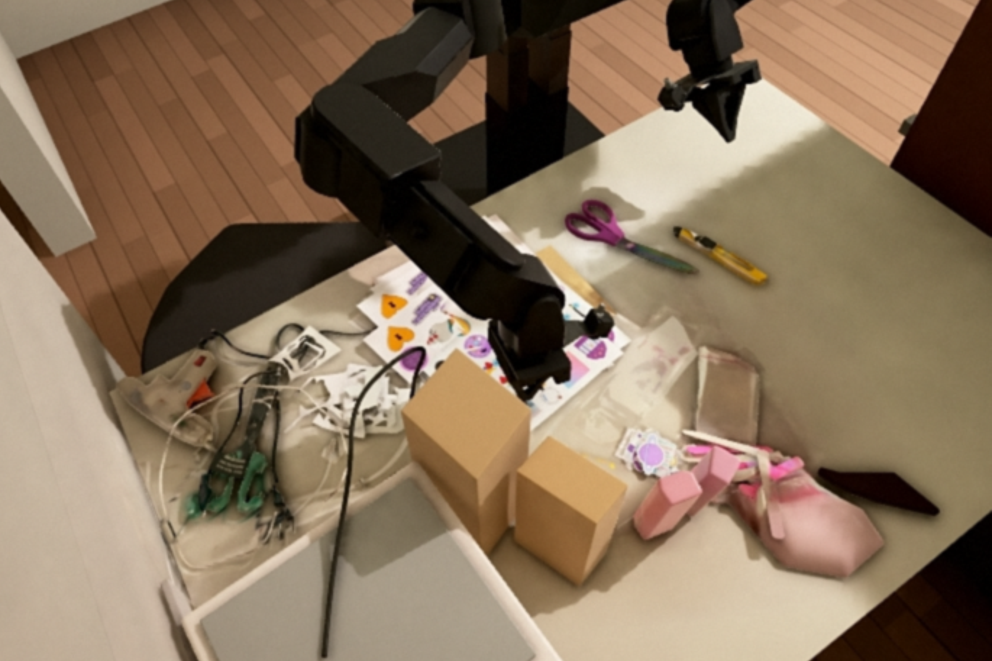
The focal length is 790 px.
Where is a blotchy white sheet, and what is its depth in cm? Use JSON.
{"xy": [639, 363], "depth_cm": 103.2}
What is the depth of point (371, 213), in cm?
88.6
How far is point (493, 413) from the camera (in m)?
0.742
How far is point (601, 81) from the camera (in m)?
2.447
